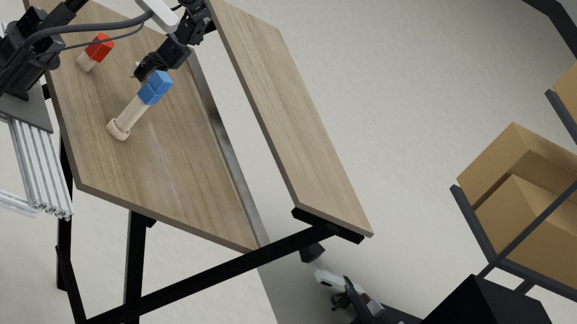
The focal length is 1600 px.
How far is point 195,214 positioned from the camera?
9.572ft

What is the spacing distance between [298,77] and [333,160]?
267 millimetres

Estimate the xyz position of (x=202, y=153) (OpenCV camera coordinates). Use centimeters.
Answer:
(-16.7, -1.7, 311.6)

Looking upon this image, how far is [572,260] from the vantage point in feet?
14.64

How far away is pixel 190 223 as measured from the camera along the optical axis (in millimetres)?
2877

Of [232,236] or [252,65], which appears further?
[252,65]

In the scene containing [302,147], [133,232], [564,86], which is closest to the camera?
[133,232]

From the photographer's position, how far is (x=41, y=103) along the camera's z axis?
2824 mm

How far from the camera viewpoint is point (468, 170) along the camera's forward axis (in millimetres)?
4532

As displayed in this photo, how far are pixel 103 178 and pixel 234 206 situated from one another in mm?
344

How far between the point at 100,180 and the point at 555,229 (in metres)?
1.90

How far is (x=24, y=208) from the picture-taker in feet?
8.58

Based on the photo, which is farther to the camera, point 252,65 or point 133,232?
point 252,65

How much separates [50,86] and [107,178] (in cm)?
23.5

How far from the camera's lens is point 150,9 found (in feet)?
8.33

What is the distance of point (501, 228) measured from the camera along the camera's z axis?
4364 mm

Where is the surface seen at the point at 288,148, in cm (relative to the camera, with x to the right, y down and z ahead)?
(0.1, -2.5, 305.3)
